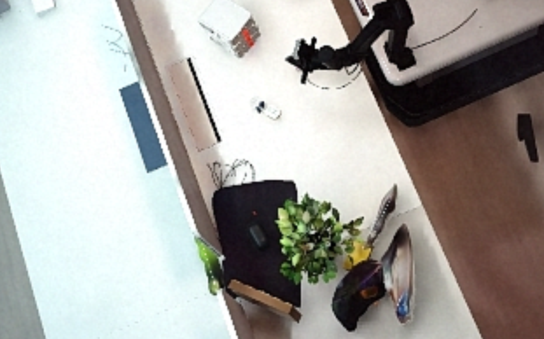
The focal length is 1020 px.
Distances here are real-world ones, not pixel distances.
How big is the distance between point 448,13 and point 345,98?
480 mm

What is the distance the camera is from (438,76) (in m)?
4.274

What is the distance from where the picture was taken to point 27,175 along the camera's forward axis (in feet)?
12.684

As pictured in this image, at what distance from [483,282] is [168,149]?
58.32 inches

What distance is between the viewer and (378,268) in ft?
10.921

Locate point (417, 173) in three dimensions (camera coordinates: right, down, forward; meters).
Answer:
(0.607, 0.018, 4.322)

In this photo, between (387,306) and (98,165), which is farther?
(98,165)

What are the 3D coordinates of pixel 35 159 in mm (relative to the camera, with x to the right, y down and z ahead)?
(-903, -37, 3880)

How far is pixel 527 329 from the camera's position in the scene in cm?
402.8

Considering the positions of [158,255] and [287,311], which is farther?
[158,255]

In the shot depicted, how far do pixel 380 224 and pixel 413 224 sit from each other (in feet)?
0.418

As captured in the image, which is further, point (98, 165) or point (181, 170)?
point (98, 165)

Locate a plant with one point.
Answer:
(310, 228)

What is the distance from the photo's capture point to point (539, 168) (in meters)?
4.221

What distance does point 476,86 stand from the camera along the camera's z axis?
424.6 cm

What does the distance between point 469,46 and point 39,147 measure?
1644 millimetres

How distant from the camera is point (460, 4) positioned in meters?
3.708

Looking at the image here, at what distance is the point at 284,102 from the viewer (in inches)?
147.06
